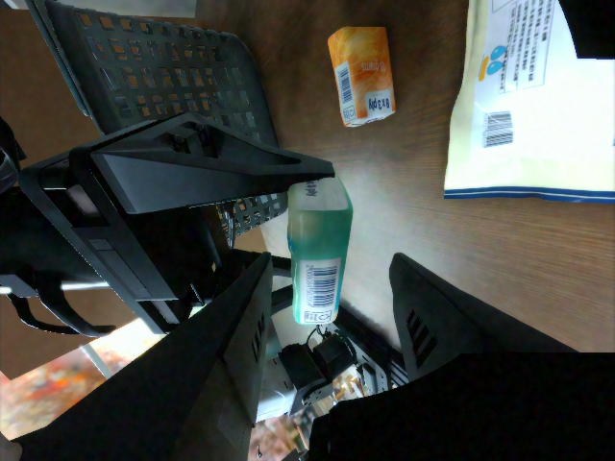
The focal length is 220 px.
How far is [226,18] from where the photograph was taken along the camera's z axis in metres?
0.460

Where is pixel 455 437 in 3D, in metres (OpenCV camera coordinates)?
(0.009, 0.012, 0.013)

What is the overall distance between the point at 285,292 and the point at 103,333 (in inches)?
3.74

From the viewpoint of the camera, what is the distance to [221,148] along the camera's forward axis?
0.364 feet

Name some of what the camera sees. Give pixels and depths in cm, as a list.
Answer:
- green tissue pack (332,220): 7.8 cm
- orange tissue pack (370,102): 19.7 cm
- grey plastic basket (105,101): 29.5 cm

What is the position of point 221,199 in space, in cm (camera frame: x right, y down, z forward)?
(-3.2, -1.2, 8.1)

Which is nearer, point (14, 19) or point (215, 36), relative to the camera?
point (215, 36)

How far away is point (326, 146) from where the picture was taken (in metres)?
0.330

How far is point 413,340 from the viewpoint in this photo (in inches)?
3.42

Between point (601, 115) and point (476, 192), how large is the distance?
0.226 ft

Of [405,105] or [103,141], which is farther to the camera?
[405,105]

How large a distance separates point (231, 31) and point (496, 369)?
0.646 metres

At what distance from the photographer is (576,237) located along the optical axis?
14.4 cm

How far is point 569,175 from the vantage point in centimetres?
12.9

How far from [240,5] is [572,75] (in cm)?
50.4

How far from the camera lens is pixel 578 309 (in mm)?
155

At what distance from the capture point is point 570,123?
11.3 cm

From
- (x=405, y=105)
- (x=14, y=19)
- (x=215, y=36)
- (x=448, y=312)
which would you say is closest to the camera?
(x=448, y=312)
